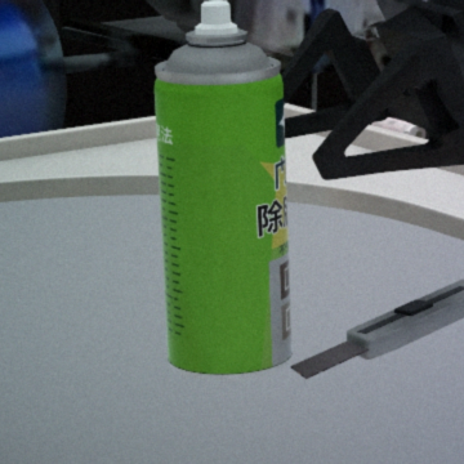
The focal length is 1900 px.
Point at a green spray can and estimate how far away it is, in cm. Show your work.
Location: (228, 81)
Opposite edges: (159, 192), (286, 187)
Size in pixels = √((286 - 159)² + (192 - 187)²) = 127 px
Physical size ≈ 6.4 cm
Depth = focal length × physical size / size in pixels = 1900 × 6.4 / 127 = 95.7 cm
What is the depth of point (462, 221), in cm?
122.5
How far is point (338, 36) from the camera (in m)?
1.03
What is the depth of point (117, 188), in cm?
137.3
